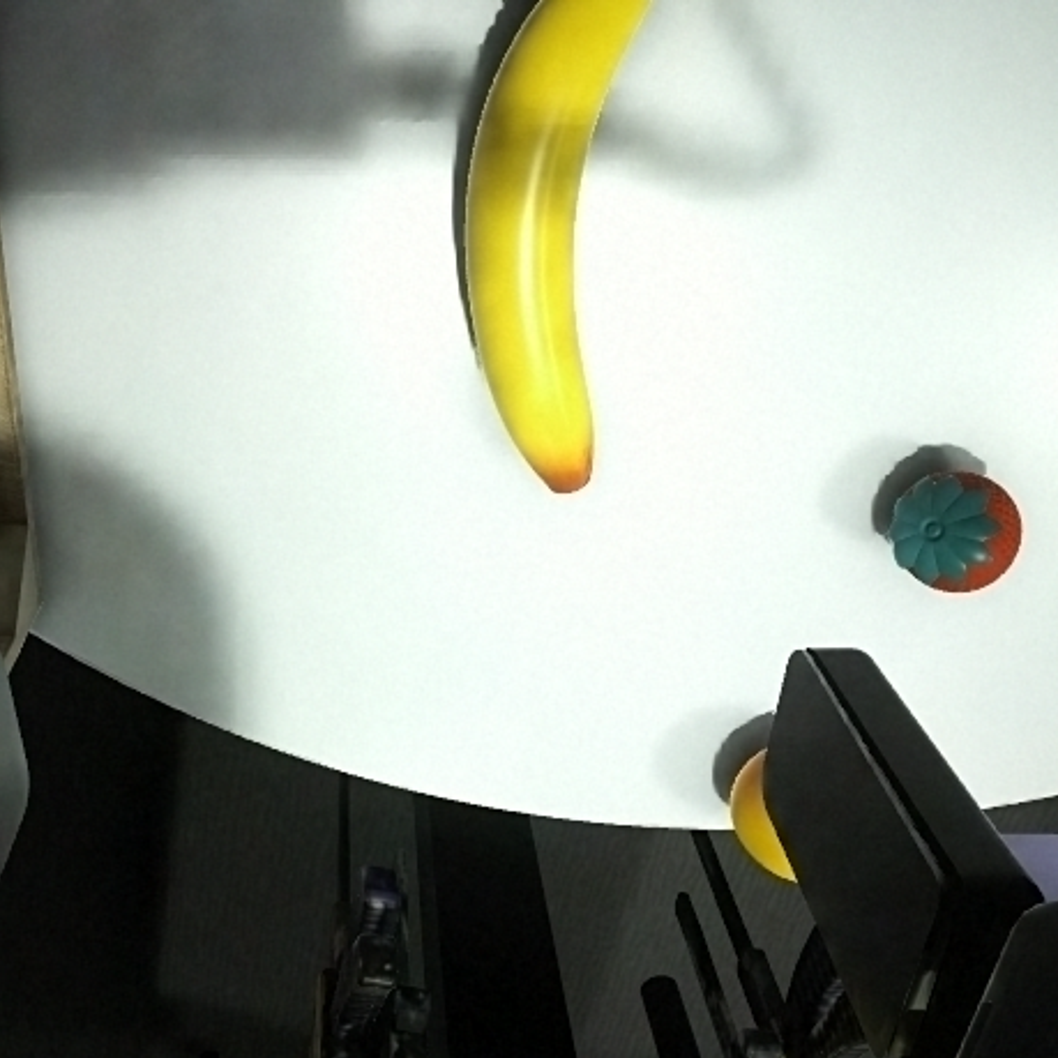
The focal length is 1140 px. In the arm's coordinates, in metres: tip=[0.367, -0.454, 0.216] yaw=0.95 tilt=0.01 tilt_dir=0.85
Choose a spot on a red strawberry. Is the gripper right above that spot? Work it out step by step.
Red strawberry: at (927, 538)
Where the gripper would land: (370, 197)
Gap right in the image ≈ 0.202 m
Gap up in the image ≈ -0.115 m
Image right, in the arm's axes = (cos(yaw), sin(yaw)) = (cos(0.95), sin(0.95)) = (0.582, 0.813)
Image up, in the arm's axes = (-sin(yaw), cos(yaw)) = (-0.813, 0.582)
Move = gap right × image right + gap up × image up = 0.202 × (0.582, 0.813) + (-0.115) × (-0.813, 0.582) = (0.211, 0.097) m
Target = tip + move = (0.367, -0.454) + (0.211, 0.097) = (0.578, -0.357) m
Length of the move = √(0.211² + 0.097²) = 0.232 m
Lined up (within 0.02 m)? 0.232 ≥ 0.02, so no
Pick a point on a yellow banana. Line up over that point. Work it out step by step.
Yellow banana: at (508, 268)
Where the gripper would land: (370, 197)
Gap right in the image ≈ 0.044 m
Gap up in the image ≈ -0.015 m
Image right, in the arm's axes = (cos(yaw), sin(yaw)) = (cos(0.95), sin(0.95)) = (0.582, 0.813)
Image up, in the arm's axes = (-sin(yaw), cos(yaw)) = (-0.813, 0.582)
Move = gap right × image right + gap up × image up = 0.044 × (0.582, 0.813) + (-0.015) × (-0.813, 0.582) = (0.038, 0.027) m
Target = tip + move = (0.367, -0.454) + (0.038, 0.027) = (0.405, -0.427) m
Length of the move = √(0.038² + 0.027²) = 0.047 m
Already lined up (within 0.02 m)? 0.047 ≥ 0.02, so no
